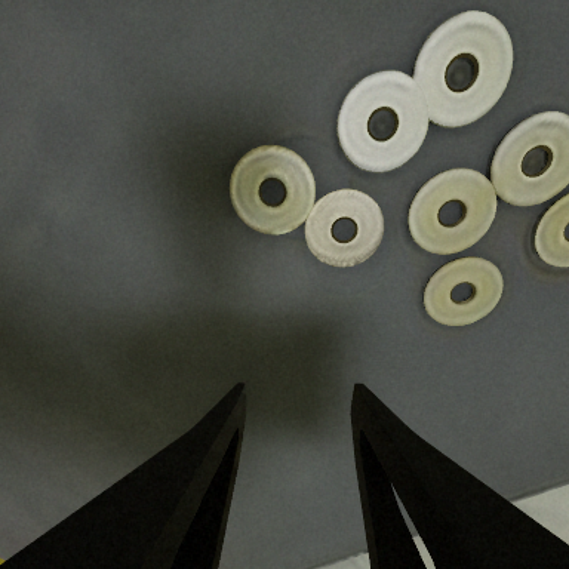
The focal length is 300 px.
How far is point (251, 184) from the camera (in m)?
0.111
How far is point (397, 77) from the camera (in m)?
0.097
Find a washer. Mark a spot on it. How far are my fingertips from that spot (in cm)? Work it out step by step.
Where the fingertips would meet: pixel (299, 397), depth ≈ 10.9 cm
Washer: pixel (317, 220), depth ≈ 11.6 cm
Forward = object depth - fingertip depth = 11.6 - 10.9 = 0.7 cm
Right of the fingertips ≈ 0.7 cm
Down from the fingertips ≈ -6.6 cm
Total distance = sqrt(forward^2 + right^2 + down^2) = sqrt(0.7^2 + 0.7^2 + (-6.6)^2) = 6.7 cm
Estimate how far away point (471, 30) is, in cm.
9.1
